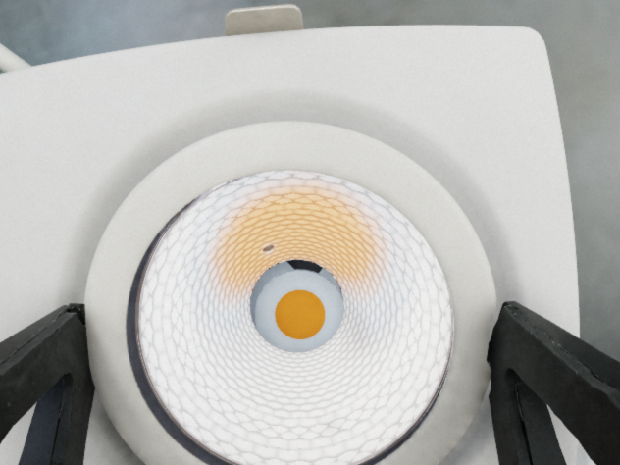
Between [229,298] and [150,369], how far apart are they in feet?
0.124

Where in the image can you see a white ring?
(442, 423)

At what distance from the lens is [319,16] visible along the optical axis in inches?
7.85

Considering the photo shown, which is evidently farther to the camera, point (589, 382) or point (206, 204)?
point (206, 204)

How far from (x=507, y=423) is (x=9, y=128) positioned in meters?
0.127

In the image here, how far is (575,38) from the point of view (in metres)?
0.199

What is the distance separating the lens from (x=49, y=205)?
99mm

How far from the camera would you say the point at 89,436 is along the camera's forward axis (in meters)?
0.098

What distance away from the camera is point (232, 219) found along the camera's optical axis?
0.120 metres

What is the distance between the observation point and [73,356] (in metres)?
0.085

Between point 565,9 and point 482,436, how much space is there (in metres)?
0.204

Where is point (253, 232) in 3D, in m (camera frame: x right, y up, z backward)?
(-0.015, 0.000, -0.130)

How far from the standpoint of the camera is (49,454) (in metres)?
0.076

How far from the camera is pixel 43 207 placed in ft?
0.325

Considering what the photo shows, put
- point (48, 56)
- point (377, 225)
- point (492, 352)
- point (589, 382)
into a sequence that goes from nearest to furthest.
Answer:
point (589, 382) → point (492, 352) → point (377, 225) → point (48, 56)

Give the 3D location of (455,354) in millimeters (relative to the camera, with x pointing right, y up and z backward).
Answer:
(29, -25, -94)

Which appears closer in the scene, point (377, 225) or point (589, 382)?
point (589, 382)
